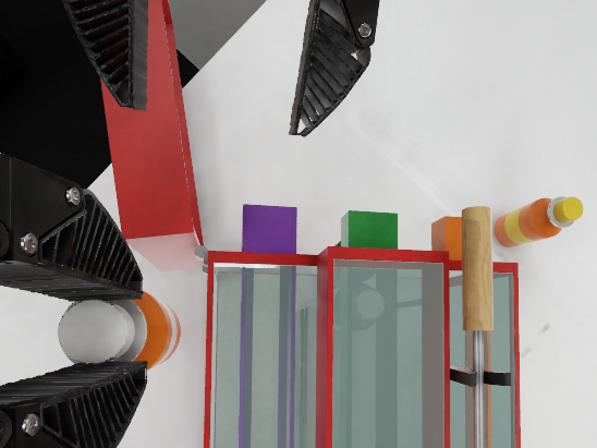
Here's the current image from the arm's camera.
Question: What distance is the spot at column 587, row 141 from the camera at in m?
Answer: 0.601

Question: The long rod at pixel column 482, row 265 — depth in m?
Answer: 0.315

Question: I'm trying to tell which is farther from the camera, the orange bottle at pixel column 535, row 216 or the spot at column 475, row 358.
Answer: orange bottle at pixel column 535, row 216

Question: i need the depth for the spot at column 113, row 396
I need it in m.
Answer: 0.160

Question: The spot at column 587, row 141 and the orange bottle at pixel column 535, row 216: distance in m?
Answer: 0.185

